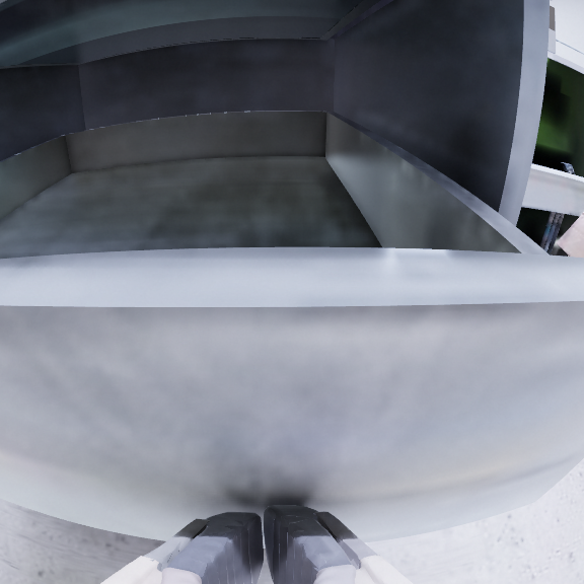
[request] Fingertips to the spot at [359, 180]: how far?
1. 33.5 centimetres
2. 48.8 centimetres
[reply] 1. 33.5 centimetres
[request] how far away is the spot at [479, 146] from the camera in this shot
1. 8.7 centimetres
2. 17.2 centimetres
[reply] 2. 17.2 centimetres
[request] From the wrist camera view, is the spot at [479, 146] on the gripper's left side?
1. No
2. Yes
[reply] 1. No
[request] I need to know whether the spot at [382, 114] is less than 19 centimetres from the hand's fingertips.
1. No
2. Yes
[reply] 1. No
[request] In the end effector frame, what up/down move lines me up with the spot at [479, 146]?
1. 17.5 centimetres up
2. 17.5 centimetres down
[reply] 1. 17.5 centimetres up
